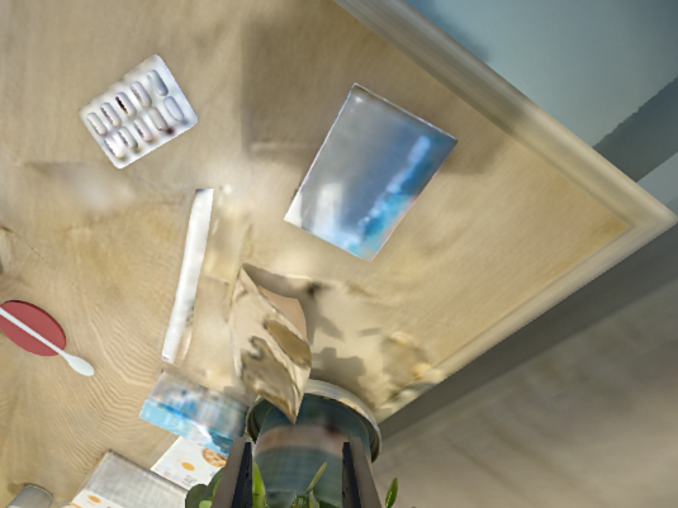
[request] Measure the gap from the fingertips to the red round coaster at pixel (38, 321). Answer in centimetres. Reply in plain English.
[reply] The red round coaster at pixel (38, 321) is 40.9 cm away.
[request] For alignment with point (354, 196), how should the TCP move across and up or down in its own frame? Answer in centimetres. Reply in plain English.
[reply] It needs 3.8 cm to the right and 9.4 cm up.
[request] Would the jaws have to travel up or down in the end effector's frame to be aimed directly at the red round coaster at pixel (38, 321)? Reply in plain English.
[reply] In the gripper frame, pointing straight at the red round coaster at pixel (38, 321) requires the gripper to move down.
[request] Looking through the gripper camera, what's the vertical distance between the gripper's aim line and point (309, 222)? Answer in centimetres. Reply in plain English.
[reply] Roughly 7.5 cm up.
